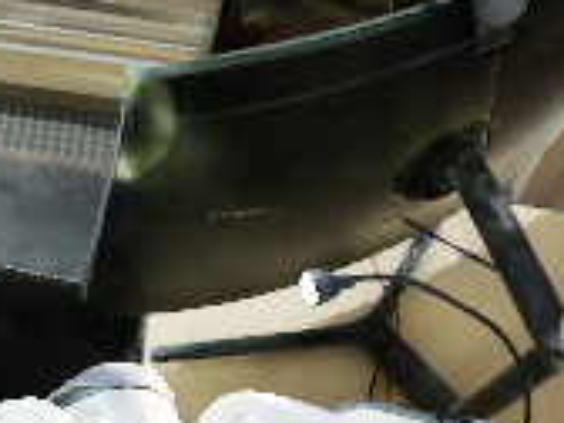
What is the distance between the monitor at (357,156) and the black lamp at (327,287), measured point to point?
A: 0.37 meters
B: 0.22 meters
B
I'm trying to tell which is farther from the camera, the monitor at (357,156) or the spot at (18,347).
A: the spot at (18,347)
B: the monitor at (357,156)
A
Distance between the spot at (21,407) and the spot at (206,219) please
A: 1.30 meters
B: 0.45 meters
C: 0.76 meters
B
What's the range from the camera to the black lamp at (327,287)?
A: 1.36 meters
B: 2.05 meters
A
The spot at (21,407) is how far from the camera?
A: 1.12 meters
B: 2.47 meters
A
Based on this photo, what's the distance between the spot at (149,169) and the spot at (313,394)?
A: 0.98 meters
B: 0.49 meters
B
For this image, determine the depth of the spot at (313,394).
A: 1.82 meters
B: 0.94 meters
A
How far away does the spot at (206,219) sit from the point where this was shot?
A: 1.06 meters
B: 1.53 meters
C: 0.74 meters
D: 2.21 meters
B
